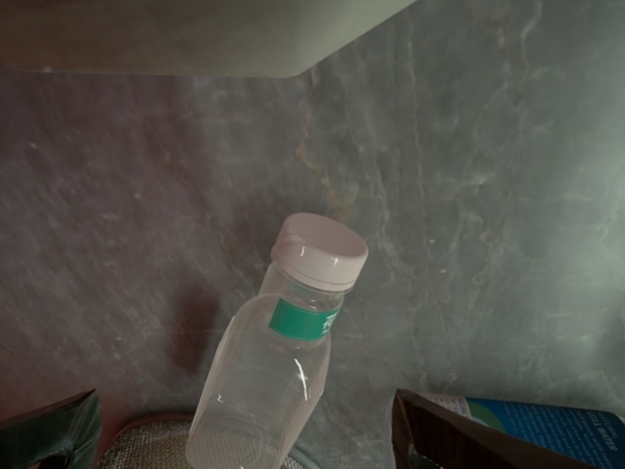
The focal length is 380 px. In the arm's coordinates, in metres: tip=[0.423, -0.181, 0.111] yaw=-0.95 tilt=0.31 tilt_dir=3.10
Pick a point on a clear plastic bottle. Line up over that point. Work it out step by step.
Clear plastic bottle: pixel (276, 359)
Where the gripper would land: (291, 279)
Offset right in the image ≈ -0.004 m
Offset up in the image ≈ -0.039 m
Image right, in the arm's axes = (cos(yaw), sin(yaw)) = (cos(-0.95), sin(-0.95)) = (0.582, -0.813)
Image up, in the arm's axes = (-sin(yaw), cos(yaw)) = (0.813, 0.582)
Move = offset right × image right + offset up × image up = -0.004 × (0.582, -0.813) + (-0.039) × (0.813, 0.582) = (-0.034, -0.019) m
New position = tip + move = (0.423, -0.181) + (-0.034, -0.019) = (0.389, -0.200) m
Length of the move = √((-0.034)² + (-0.019)²) = 0.039 m
Already lined up (within 0.02 m)? 0.039 ≥ 0.02, so no
